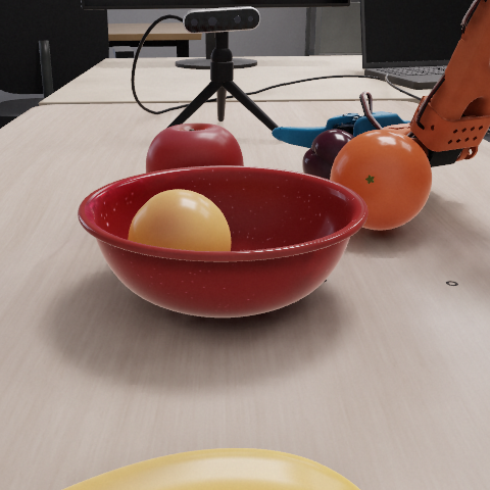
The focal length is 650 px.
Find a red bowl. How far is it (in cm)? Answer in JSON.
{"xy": [306, 234], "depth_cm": 42.1}
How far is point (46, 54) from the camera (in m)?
2.319
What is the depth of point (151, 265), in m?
0.321
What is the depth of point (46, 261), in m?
0.437
